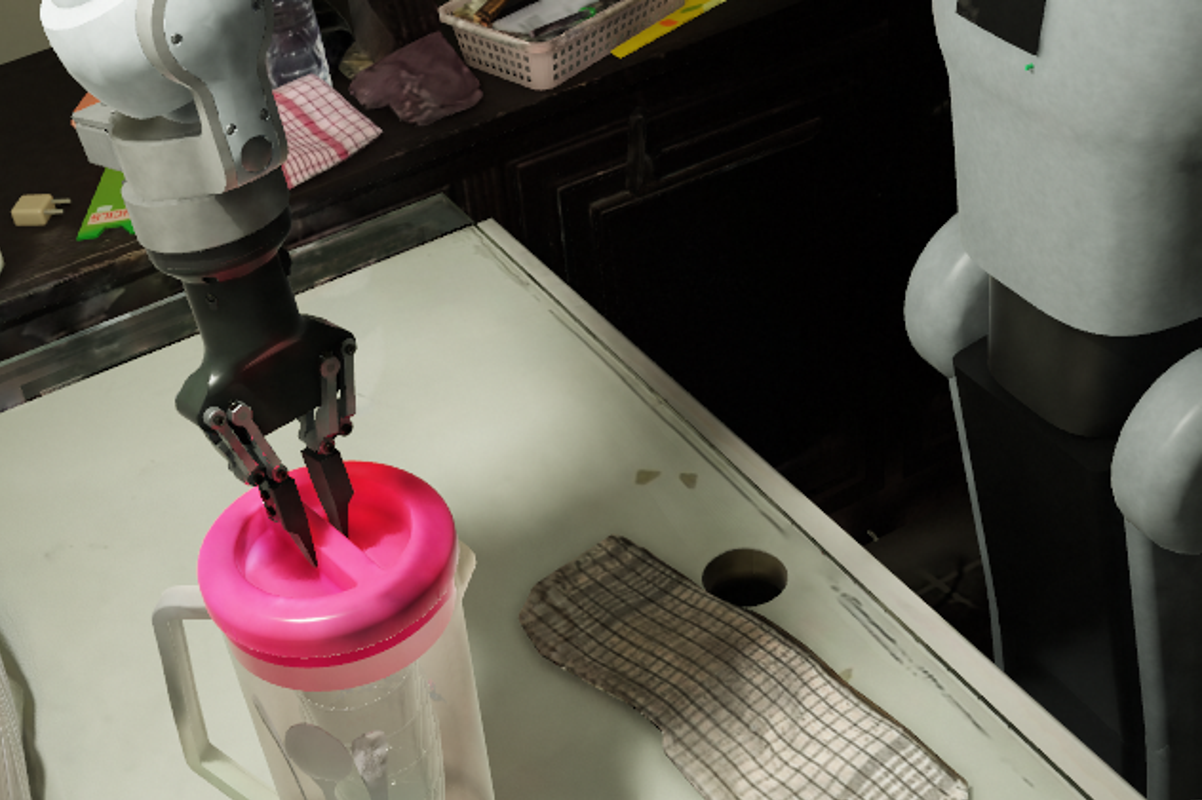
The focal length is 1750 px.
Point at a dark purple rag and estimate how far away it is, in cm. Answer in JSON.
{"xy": [406, 84], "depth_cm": 171.6}
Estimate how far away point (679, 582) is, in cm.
123.3
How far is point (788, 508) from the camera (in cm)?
128.7
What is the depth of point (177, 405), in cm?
85.6
